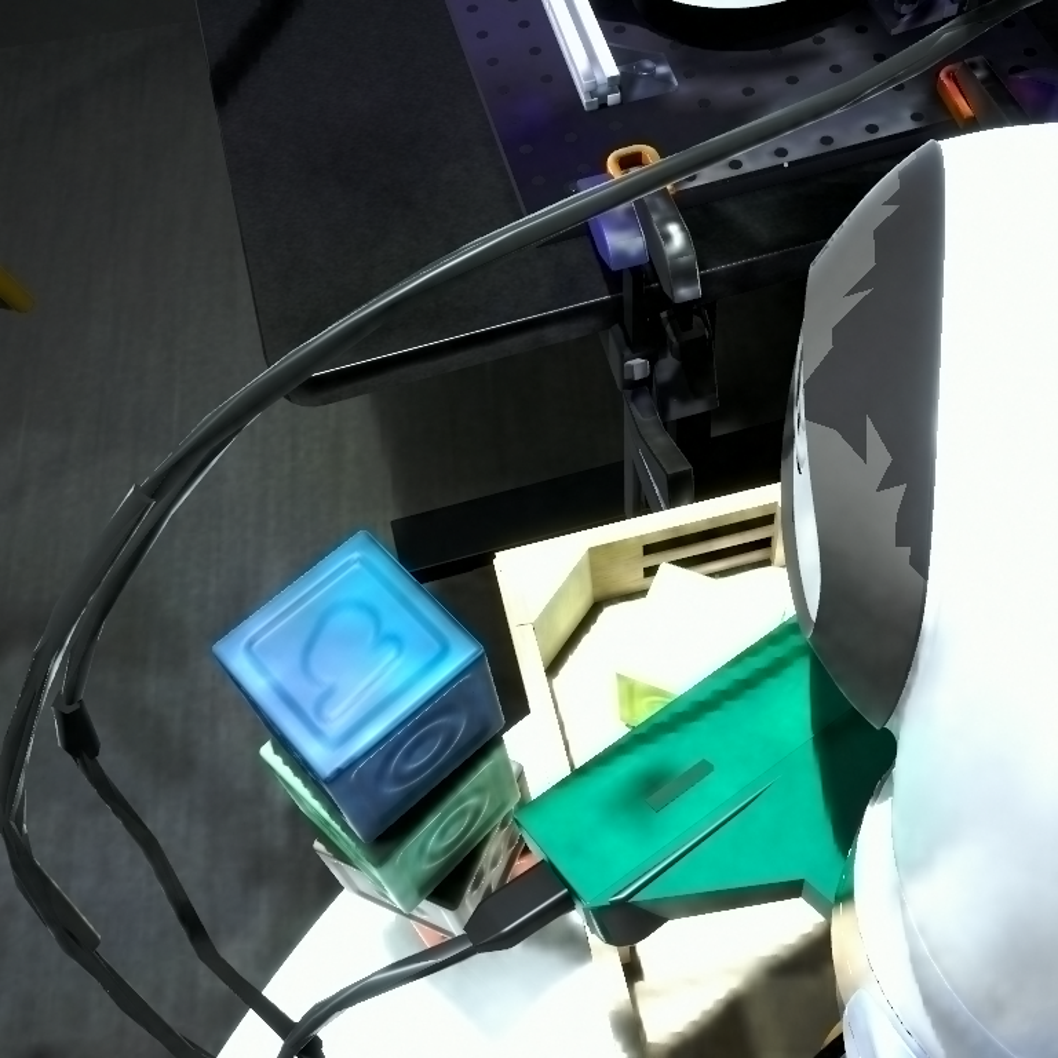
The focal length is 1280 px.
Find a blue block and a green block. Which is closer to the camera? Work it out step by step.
Blue block: at (354, 722), depth ≈ 32.8 cm
Green block: at (418, 852), depth ≈ 38.1 cm
Compare the depths: 32.8 < 38.1
Answer: blue block
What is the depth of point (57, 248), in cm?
173.1
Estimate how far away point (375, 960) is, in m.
0.506
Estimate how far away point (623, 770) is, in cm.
32.0
